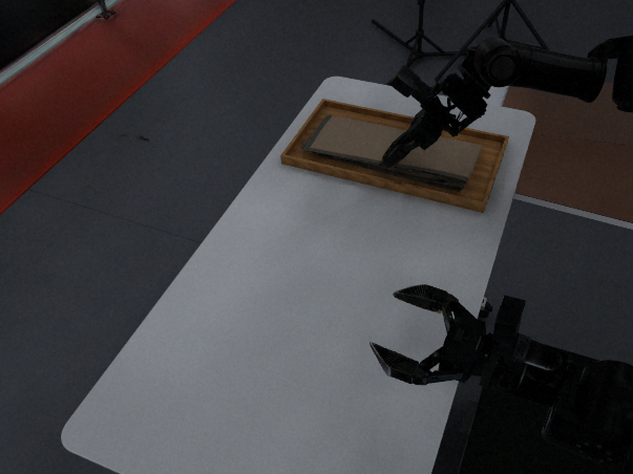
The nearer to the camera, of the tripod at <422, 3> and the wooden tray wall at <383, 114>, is the wooden tray wall.
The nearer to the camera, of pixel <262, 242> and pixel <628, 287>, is pixel <262, 242>.
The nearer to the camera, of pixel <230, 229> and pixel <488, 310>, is pixel <230, 229>.
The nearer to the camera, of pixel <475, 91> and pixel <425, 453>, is pixel <425, 453>.
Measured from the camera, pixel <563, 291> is two hundred five centimetres away.
